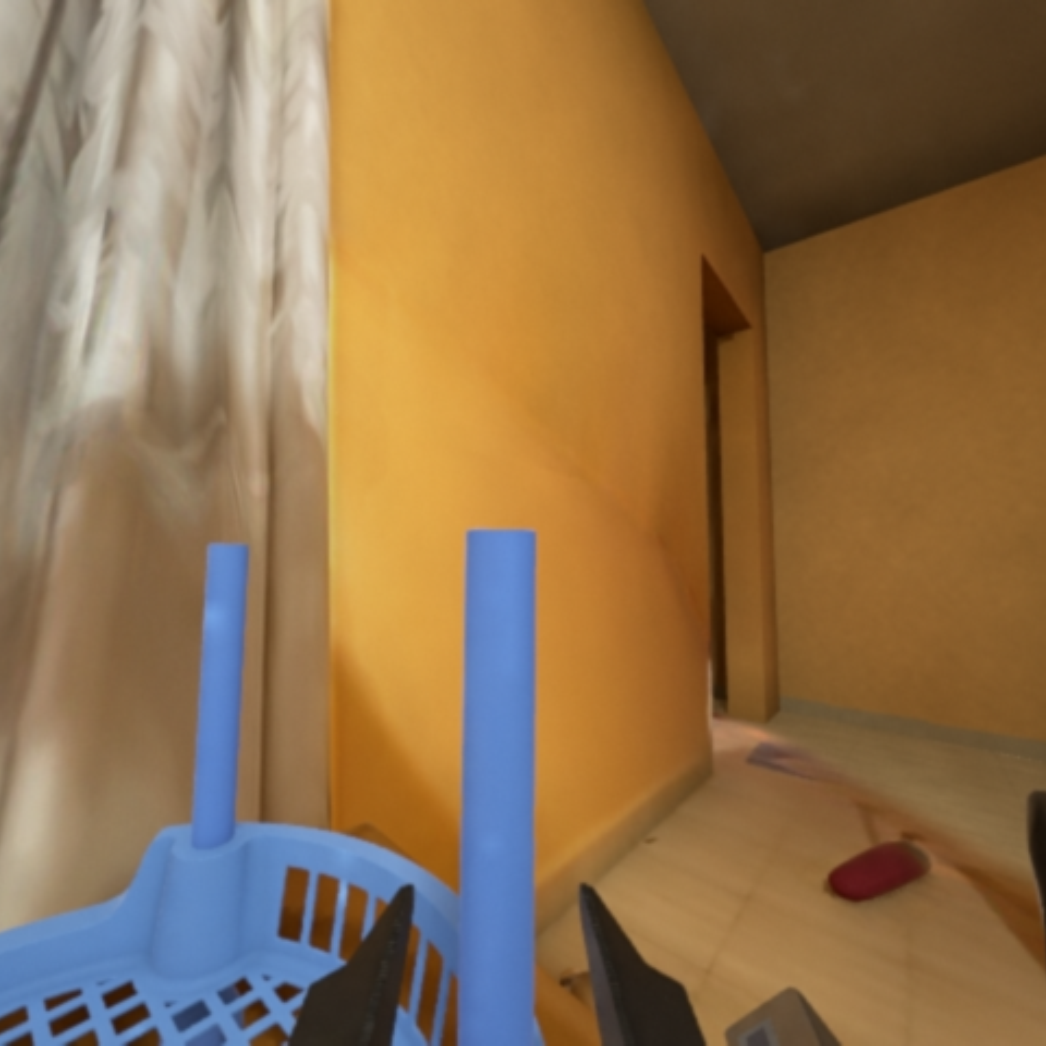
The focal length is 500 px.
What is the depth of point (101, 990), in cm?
24.7
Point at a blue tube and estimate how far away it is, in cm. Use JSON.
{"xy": [511, 833], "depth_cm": 13.4}
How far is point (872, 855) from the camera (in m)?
1.243
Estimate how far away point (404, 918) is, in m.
0.112
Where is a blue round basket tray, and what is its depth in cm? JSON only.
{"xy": [212, 914], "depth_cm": 25.8}
